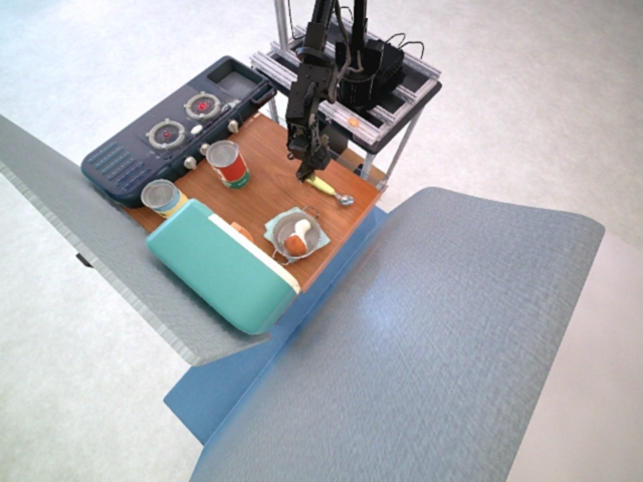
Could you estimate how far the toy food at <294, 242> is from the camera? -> around 0.445 m
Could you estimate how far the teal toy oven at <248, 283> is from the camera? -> around 0.318 m
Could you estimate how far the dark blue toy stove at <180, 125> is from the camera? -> around 0.536 m
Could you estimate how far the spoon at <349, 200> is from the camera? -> around 0.526 m
